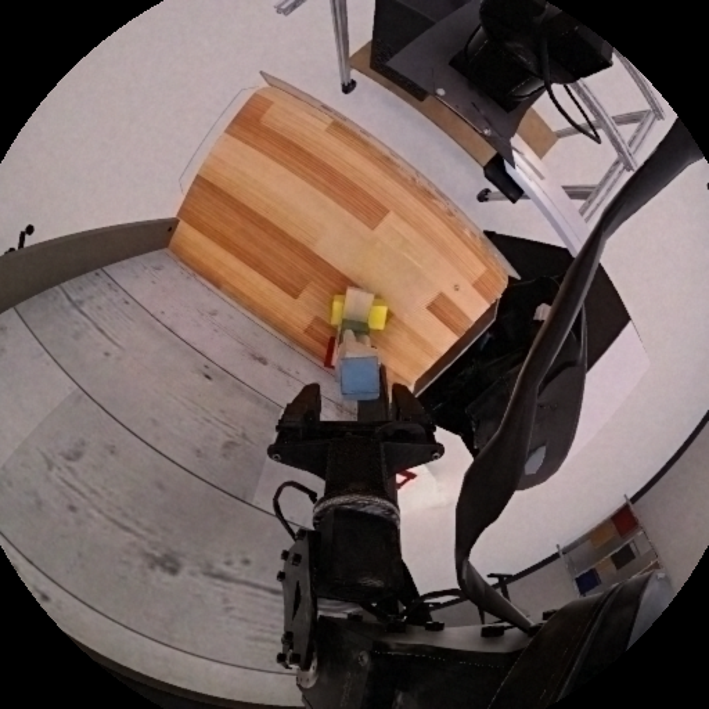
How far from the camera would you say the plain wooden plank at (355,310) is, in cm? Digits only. 28.3
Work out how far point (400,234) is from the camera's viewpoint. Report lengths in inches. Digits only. 11.3
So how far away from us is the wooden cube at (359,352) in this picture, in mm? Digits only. 221
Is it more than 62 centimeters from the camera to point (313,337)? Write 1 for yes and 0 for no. 0
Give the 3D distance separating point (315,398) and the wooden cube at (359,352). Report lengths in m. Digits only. 0.058
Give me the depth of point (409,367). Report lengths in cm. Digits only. 36.5
